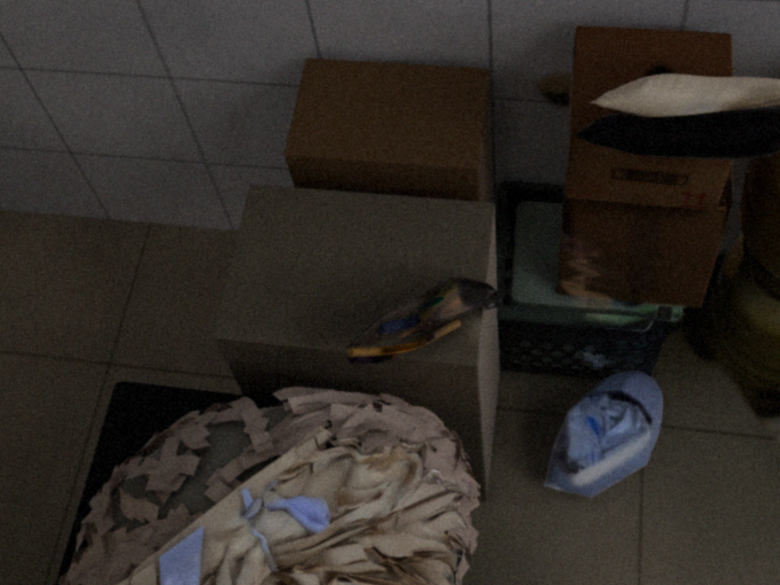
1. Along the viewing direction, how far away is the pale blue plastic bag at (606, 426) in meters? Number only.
2.25
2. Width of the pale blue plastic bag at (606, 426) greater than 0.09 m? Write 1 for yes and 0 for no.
1
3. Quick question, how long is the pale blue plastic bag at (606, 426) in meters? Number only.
0.28
